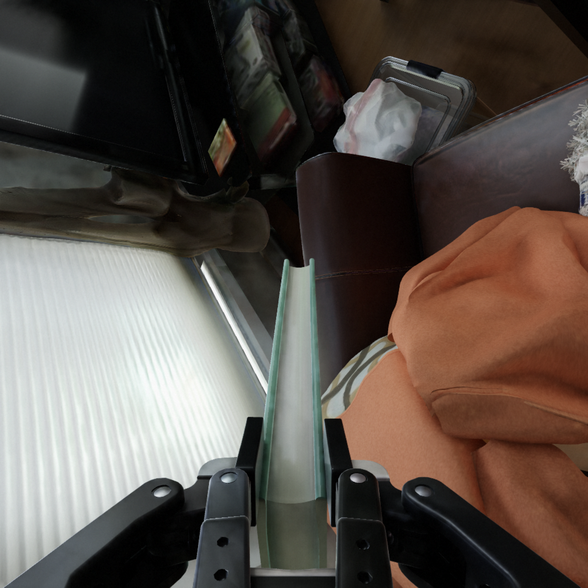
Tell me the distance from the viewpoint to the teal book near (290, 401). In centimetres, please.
20.2 centimetres.
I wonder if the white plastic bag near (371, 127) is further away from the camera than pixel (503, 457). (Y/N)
Y.
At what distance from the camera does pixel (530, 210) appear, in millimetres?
565 millimetres.
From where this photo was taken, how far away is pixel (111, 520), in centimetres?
10.7 centimetres.
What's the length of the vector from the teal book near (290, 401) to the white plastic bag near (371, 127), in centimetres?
100.0 centimetres.
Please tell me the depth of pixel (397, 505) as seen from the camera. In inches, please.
4.8 inches.
